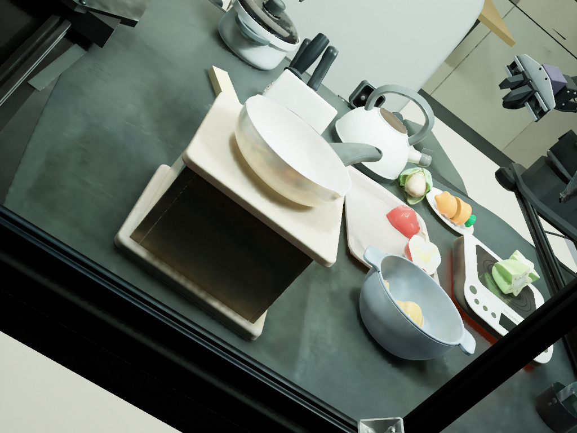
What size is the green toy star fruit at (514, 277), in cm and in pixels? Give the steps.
Actual size: about 4.6 cm
Edge pixels: (499, 261), (523, 287)
Size in pixels = sqrt((523 - 499)^2 + (287 - 261)^2) = 35 px
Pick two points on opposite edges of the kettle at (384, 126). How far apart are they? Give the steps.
Actual size: about 11.3 cm
Edge pixels: (365, 103), (414, 162)
Size in pixels = sqrt((414 - 365)^2 + (162 - 103)^2) = 77 px
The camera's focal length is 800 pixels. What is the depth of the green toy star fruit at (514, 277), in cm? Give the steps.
Depth = focal length * actual size / size in pixels = 800 * 4.6 / 35 = 105.1 cm
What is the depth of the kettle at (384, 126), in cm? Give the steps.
Depth = focal length * actual size / size in pixels = 800 * 11.3 / 77 = 117.4 cm
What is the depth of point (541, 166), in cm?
157.5
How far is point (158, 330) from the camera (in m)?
0.617
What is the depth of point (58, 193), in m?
0.664
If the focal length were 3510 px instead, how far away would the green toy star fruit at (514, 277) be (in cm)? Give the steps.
Depth = focal length * actual size / size in pixels = 3510 * 4.6 / 35 = 461.3 cm
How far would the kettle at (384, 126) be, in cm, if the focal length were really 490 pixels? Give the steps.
Depth = focal length * actual size / size in pixels = 490 * 11.3 / 77 = 71.9 cm
